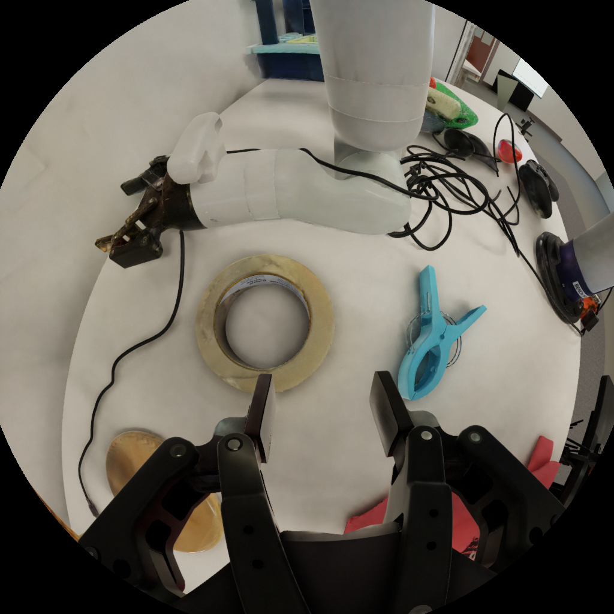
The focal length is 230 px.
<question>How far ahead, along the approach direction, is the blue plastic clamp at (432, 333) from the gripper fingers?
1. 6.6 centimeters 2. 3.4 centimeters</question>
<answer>1.</answer>
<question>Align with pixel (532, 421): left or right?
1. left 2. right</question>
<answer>2.</answer>
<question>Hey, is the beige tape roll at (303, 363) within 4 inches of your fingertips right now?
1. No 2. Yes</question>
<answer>2.</answer>
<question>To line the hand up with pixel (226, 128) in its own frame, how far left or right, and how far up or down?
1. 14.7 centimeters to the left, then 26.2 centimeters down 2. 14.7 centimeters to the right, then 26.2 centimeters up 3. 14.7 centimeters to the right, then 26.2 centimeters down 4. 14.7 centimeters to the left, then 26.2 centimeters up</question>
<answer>4.</answer>
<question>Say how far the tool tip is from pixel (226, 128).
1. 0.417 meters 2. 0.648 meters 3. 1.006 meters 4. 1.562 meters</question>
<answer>1.</answer>
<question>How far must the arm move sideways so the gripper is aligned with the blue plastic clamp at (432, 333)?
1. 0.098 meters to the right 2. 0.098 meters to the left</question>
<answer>1.</answer>
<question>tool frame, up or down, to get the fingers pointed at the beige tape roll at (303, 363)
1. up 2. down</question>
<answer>2.</answer>
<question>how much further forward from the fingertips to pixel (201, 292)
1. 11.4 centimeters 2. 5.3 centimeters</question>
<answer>1.</answer>
